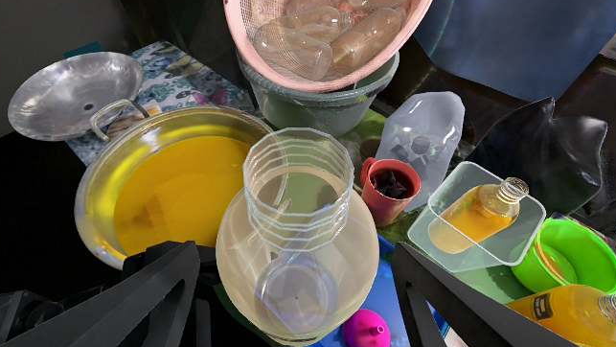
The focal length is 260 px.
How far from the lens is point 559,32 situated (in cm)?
41.5

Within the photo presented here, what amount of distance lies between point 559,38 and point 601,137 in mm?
157

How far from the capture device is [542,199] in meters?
0.41

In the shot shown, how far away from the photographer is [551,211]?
0.42 m

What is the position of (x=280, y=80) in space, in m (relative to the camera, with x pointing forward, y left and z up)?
(0.466, 0.052, 0.164)

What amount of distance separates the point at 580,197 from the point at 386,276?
0.953 feet

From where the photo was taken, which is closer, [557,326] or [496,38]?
[557,326]

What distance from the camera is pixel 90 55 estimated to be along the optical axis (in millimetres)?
586

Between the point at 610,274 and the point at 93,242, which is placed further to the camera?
the point at 610,274

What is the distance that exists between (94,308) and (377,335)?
0.35m

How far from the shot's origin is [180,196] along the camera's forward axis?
0.39 m

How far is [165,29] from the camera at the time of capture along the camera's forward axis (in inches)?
55.30

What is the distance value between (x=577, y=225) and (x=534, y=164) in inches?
4.54

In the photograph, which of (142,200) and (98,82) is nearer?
(142,200)

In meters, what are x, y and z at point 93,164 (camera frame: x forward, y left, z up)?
(0.346, 0.300, 0.013)

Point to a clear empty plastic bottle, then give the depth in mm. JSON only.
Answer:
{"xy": [314, 59], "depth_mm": 421}

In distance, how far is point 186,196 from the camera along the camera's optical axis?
390mm

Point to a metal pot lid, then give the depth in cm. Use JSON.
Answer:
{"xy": [51, 106], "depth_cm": 53.5}

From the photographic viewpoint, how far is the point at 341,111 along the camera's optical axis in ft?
1.64
